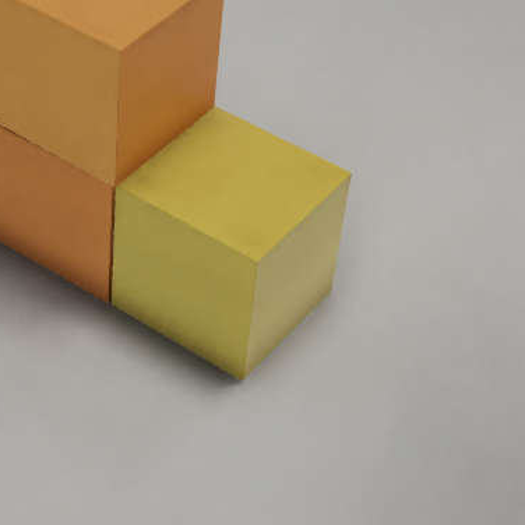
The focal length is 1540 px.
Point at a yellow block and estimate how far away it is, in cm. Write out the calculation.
Location: (239, 215)
Edges: (166, 336), (281, 139)
Size in the image = √((281 - 166)² + (336 - 139)²) = 228 px
Physical size ≈ 5.6 cm
Distance from the camera = focal length · physical size / size in the image = 1540 · 5.6 / 228 = 37.8 cm
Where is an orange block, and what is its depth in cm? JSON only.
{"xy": [50, 214], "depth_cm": 38.5}
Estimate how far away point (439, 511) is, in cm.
34.2
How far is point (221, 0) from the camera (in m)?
0.36
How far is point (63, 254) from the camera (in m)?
0.39
